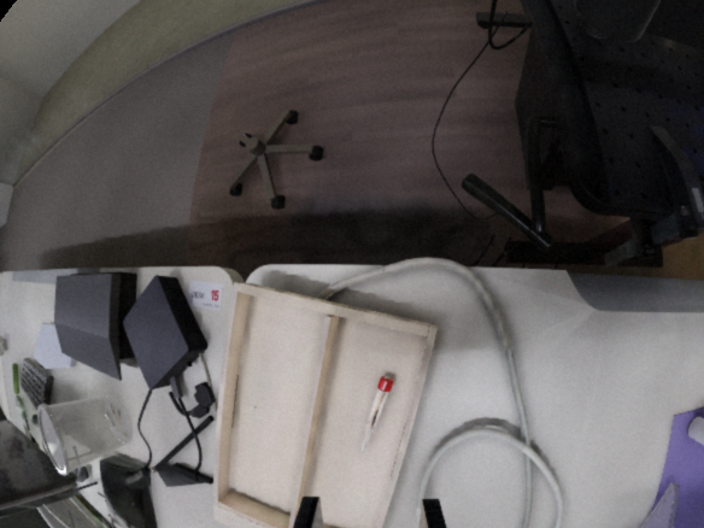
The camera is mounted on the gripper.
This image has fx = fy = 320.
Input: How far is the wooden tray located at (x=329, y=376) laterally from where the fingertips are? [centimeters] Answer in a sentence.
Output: Taken left-right from the claw, the wooden tray located at (x=329, y=376) is located 4.0 cm left.
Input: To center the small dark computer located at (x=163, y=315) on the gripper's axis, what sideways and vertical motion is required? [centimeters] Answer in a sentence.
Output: In the end effector's frame, pointing the fingers straight at the small dark computer located at (x=163, y=315) calls for a shift of 24.2 cm left and 5.5 cm up.
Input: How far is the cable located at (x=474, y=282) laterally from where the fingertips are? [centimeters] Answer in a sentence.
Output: Taken left-right from the claw, the cable located at (x=474, y=282) is located 8.5 cm right.
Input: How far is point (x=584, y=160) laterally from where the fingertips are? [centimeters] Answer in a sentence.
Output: Taken left-right from the claw, point (x=584, y=160) is located 18.8 cm right.
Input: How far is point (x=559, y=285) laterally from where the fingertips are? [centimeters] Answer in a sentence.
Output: Taken left-right from the claw, point (x=559, y=285) is located 16.4 cm right.
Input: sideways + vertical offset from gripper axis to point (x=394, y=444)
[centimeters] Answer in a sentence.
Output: Aligning the claw with point (x=394, y=444) in the end effector's frame takes 2.0 cm right and 5.7 cm down.
